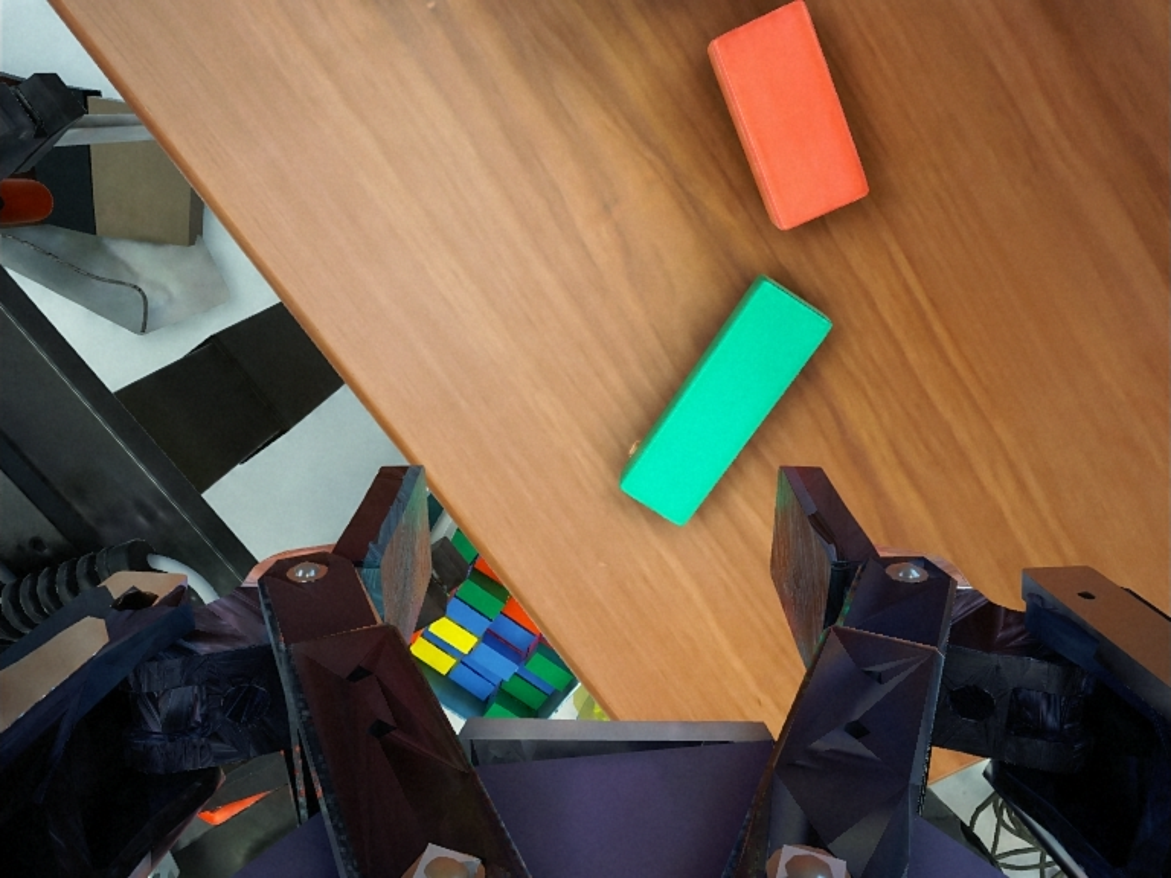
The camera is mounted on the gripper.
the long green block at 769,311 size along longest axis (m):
0.091
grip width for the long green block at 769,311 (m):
0.030
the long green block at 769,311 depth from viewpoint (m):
0.308
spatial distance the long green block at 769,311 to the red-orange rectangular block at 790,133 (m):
0.059
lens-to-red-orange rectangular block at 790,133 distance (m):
0.275
